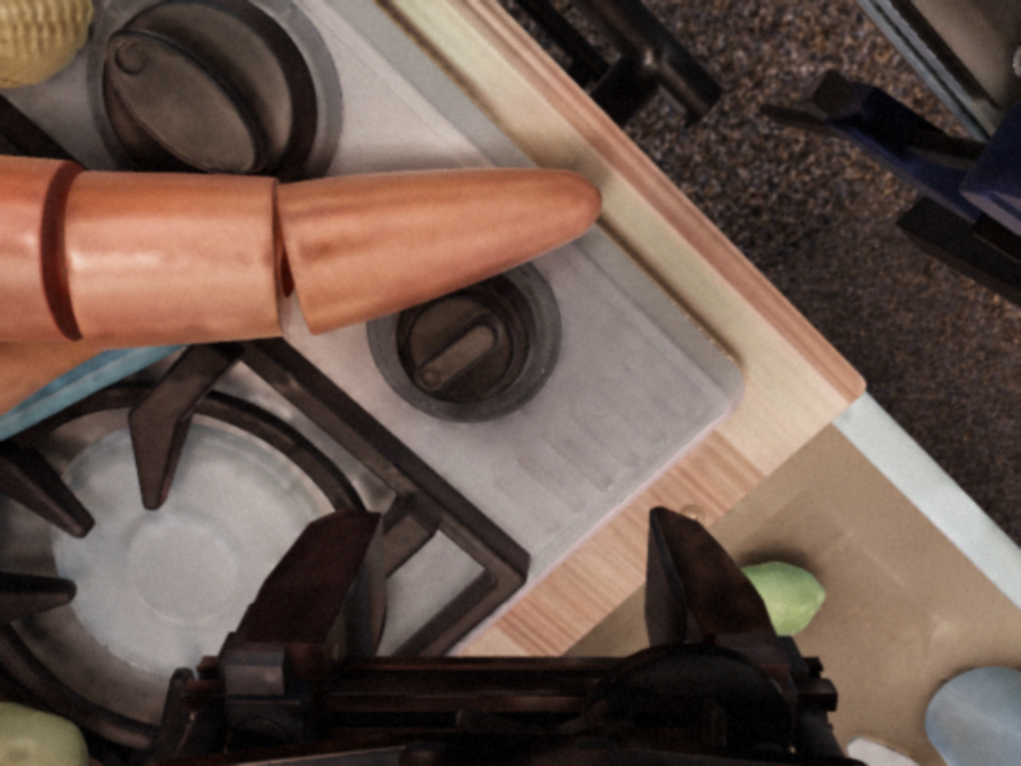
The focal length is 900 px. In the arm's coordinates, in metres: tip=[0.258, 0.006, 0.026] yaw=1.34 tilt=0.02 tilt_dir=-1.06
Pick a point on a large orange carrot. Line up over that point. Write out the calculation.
Large orange carrot: at (78, 248)
Going straight down, the gripper lands at: (514, 445)
Error right in the picture ≈ -0.083 m
Error up in the picture ≈ 0.062 m
Picture right, in the arm's axes = (cos(yaw), sin(yaw)) = (cos(1.34), sin(1.34)) = (0.229, 0.973)
Picture up, in the arm's axes = (-sin(yaw), cos(yaw)) = (-0.973, 0.229)
Move = error right × picture right + error up × picture up = -0.083 × (0.229, 0.973) + 0.062 × (-0.973, 0.229) = (-0.079, -0.067) m
Target = tip + move = (0.258, 0.006) + (-0.079, -0.067) = (0.179, -0.061) m
Distance to move = √((-0.079)² + (-0.067)²) = 0.104 m
Lined up to begin with (within 0.02 m)? 0.104 ≥ 0.02, so no
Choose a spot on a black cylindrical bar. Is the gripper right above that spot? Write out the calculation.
Black cylindrical bar: at (656, 58)
Going straight down, the gripper lands at: (514, 445)
Error right in the picture ≈ 0.039 m
Error up in the picture ≈ 0.095 m
Picture right, in the arm's axes = (cos(yaw), sin(yaw)) = (cos(1.34), sin(1.34)) = (0.229, 0.973)
Picture up, in the arm's axes = (-sin(yaw), cos(yaw)) = (-0.973, 0.229)
Move = error right × picture right + error up × picture up = 0.039 × (0.229, 0.973) + 0.095 × (-0.973, 0.229) = (-0.084, 0.060) m
Target = tip + move = (0.258, 0.006) + (-0.084, 0.060) = (0.174, 0.066) m
Distance to move = √((-0.084)² + 0.060²) = 0.103 m
Lined up (within 0.02 m)? 0.103 ≥ 0.02, so no
